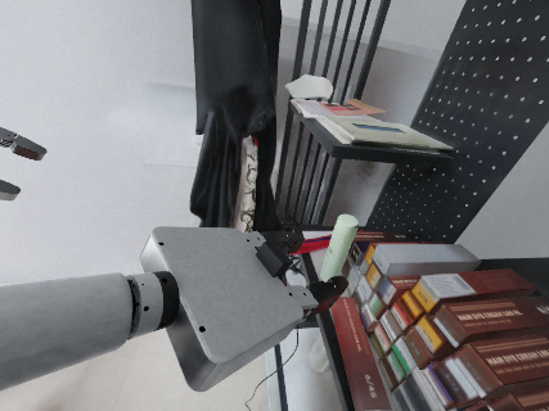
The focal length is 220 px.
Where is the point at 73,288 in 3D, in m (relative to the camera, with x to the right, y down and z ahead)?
(-0.123, 0.051, 0.144)

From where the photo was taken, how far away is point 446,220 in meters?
0.491

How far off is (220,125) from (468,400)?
33.51 inches

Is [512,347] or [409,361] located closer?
[512,347]

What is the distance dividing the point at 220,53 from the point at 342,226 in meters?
0.657

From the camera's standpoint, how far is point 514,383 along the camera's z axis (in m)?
0.205

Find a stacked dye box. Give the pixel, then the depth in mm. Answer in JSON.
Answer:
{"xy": [397, 346], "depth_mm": 349}

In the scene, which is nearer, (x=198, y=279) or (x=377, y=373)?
(x=198, y=279)

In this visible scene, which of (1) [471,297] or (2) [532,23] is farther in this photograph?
(2) [532,23]

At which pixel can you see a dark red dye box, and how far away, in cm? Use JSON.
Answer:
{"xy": [369, 382], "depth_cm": 34.5}

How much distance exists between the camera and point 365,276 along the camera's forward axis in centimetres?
44.1

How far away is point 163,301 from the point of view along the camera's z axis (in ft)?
0.579

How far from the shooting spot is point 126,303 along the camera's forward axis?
15.6cm

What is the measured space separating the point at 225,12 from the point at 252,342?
82.3cm

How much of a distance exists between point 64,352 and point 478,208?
61.2cm

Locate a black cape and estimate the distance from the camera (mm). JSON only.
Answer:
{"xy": [233, 64], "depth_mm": 703}

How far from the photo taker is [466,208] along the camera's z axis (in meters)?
0.448

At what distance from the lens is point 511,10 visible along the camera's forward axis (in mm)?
380

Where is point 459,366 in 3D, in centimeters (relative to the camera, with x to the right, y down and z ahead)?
(21.7, 18.8, 24.5)

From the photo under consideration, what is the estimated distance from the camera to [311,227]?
0.724 metres
